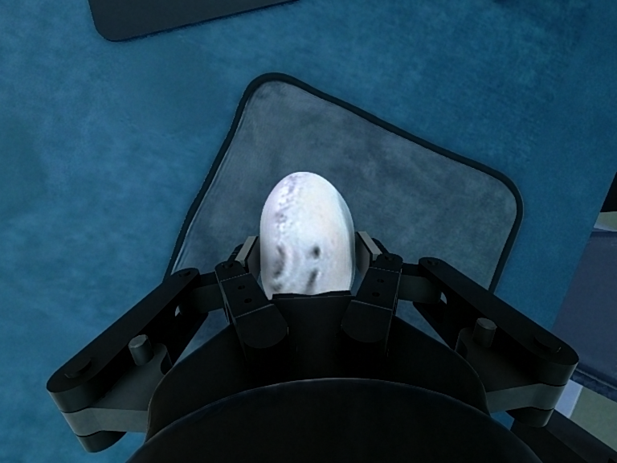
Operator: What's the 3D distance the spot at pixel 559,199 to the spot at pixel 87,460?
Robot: 19.9 in
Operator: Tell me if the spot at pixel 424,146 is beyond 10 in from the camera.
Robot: no
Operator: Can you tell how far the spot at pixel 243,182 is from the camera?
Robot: 8.1 in
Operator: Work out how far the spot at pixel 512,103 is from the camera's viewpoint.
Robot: 8.7 in
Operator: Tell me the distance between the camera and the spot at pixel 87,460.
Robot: 8.0 in
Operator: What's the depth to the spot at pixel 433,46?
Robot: 8.6 in
